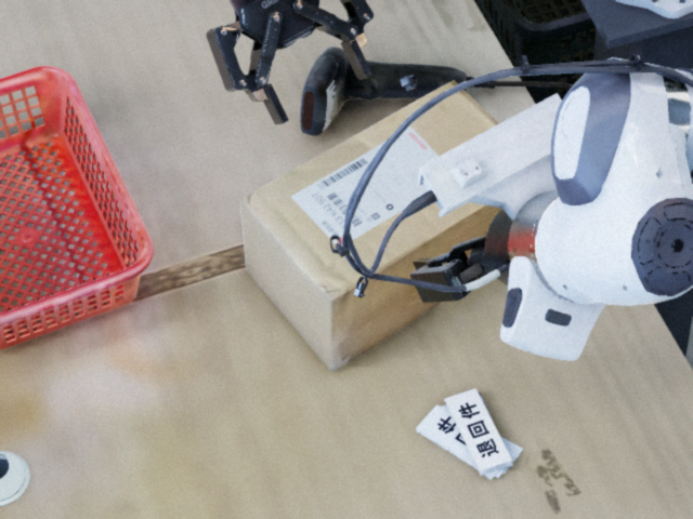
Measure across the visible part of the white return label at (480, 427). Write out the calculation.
Physical span ≈ 2.9 cm
Opposite edges: (463, 436), (492, 422)
Apparent span = √((492 − 463)² + (436 − 422)²) = 32 px
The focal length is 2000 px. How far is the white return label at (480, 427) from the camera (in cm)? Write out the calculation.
Distance = focal length × physical span ÷ apparent span = 2000 × 2.9 ÷ 32 = 181.2 cm
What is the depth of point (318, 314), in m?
1.746
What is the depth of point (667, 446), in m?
1.720
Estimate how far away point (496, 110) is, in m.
1.963
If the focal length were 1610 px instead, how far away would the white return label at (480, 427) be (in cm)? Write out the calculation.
Distance = focal length × physical span ÷ apparent span = 1610 × 2.9 ÷ 32 = 145.9 cm
